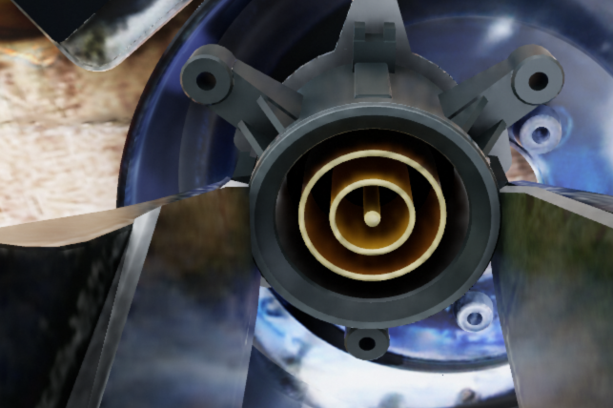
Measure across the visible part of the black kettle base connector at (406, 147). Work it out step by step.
Actual size ≈ 4.9 cm
Opposite edges: (249, 220), (564, 76)
Apparent size = √((564 − 249)² + (220 − 76)²) = 346 px
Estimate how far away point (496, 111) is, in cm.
10.5
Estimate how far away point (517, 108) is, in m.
0.10
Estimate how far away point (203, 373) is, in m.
0.07
